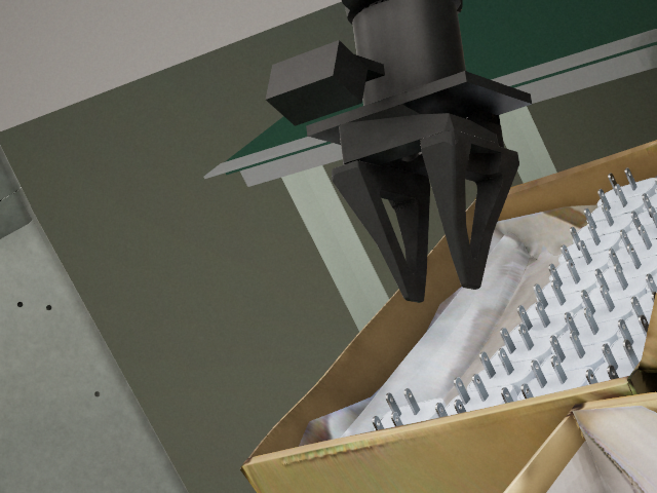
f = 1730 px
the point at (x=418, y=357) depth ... 112.2 cm.
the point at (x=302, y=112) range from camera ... 85.8 cm.
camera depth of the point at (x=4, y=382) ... 128.3 cm.
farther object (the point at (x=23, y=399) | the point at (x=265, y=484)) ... The point at (x=23, y=399).
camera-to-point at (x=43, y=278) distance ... 128.2 cm.
